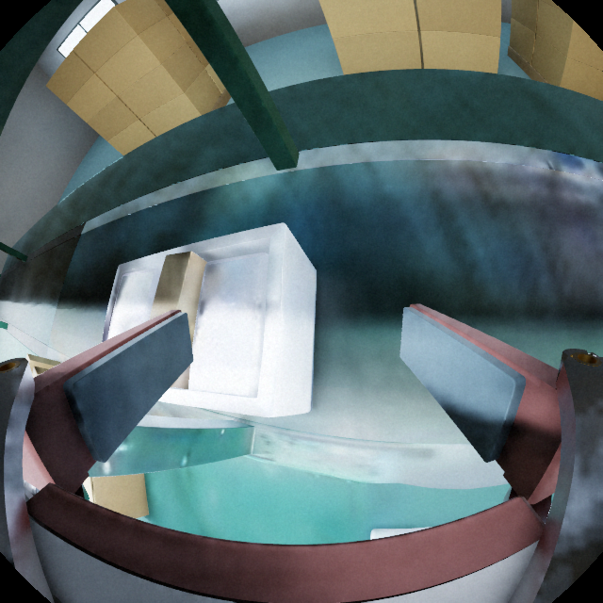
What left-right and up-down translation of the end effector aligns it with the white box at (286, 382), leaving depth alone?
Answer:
Left 10 millimetres, down 80 millimetres
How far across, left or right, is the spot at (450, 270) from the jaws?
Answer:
Right 179 millimetres
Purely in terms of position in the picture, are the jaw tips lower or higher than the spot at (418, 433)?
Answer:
Higher
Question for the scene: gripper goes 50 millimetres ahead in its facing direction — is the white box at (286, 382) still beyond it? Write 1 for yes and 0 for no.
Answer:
1
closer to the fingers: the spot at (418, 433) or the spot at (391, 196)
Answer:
The spot at (418, 433)
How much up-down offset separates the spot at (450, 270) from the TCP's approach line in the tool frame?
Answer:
Up 10 millimetres
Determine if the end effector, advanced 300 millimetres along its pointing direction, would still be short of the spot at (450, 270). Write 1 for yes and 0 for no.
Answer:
0
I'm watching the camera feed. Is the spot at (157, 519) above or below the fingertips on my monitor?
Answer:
Below
